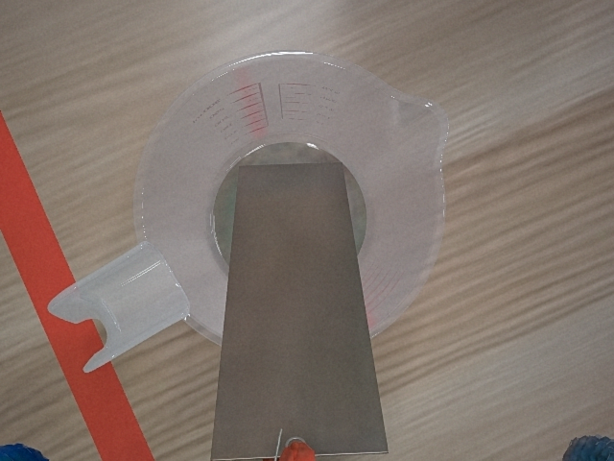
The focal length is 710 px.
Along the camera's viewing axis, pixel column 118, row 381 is 29.7 cm out.
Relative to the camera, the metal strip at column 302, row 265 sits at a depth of 23.9 cm.
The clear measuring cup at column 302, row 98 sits 25.1 cm from the camera.
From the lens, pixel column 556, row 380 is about 30.2 cm away.
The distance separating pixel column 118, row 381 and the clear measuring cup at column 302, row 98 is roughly 14.3 cm.
